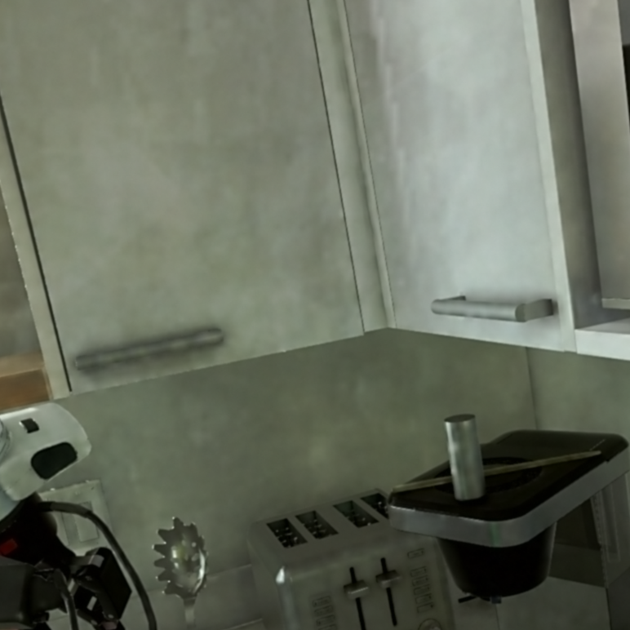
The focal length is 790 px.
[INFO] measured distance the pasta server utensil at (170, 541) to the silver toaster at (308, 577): 0.242 metres
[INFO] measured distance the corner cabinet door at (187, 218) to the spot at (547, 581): 0.612 metres
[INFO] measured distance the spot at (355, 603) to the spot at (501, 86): 0.721 metres
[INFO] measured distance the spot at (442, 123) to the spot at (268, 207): 0.287 metres
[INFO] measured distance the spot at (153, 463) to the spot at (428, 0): 0.838 metres
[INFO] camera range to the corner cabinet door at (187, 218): 0.975 metres
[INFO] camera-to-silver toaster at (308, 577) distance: 1.050 metres
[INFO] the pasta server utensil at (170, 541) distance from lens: 0.895 metres
